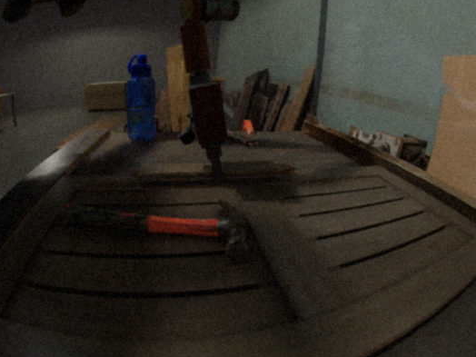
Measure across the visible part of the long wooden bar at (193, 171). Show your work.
True size: about 30.6 cm
Edges: (131, 173), (295, 169)
Apparent size = sqrt((295 - 131)^2 + (173 - 169)^2) = 164 px
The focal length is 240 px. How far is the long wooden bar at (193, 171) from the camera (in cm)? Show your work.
Depth = focal length * true size / apparent size = 240 * 30.6 / 164 = 44.8 cm
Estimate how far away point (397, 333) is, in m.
0.152
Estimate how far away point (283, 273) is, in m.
0.235
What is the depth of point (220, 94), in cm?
32.3
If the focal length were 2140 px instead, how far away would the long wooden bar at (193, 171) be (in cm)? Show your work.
Depth = focal length * true size / apparent size = 2140 * 30.6 / 164 = 399.3 cm
